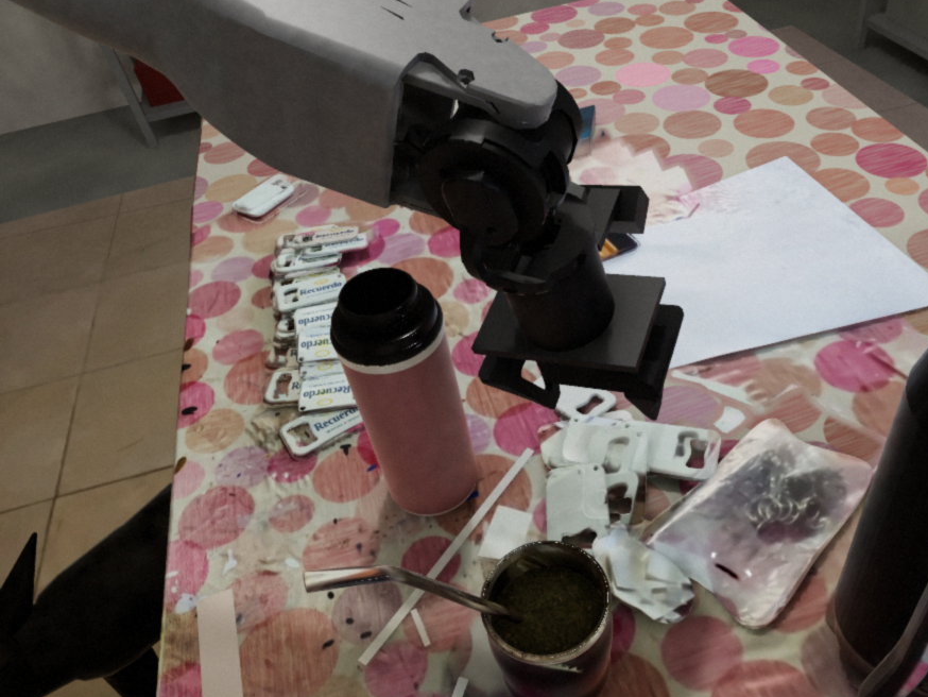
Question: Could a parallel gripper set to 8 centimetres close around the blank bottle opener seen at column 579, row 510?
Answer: yes

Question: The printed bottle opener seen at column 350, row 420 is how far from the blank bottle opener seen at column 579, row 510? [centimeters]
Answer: 23 centimetres

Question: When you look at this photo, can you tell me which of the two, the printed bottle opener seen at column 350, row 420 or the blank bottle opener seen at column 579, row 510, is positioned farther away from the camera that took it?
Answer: the printed bottle opener

